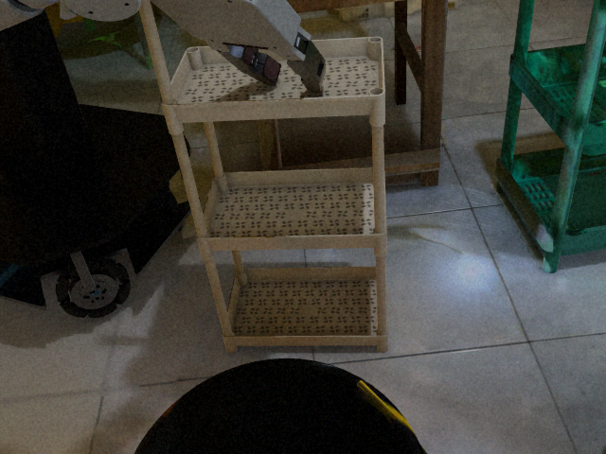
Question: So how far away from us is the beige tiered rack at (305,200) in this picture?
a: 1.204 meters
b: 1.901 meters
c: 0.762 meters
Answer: a

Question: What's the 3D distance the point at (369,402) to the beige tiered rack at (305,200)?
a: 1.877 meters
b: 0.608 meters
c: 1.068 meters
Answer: b

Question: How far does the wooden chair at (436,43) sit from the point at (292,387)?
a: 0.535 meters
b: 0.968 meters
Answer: b

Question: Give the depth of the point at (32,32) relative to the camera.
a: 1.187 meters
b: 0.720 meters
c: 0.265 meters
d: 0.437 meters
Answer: a

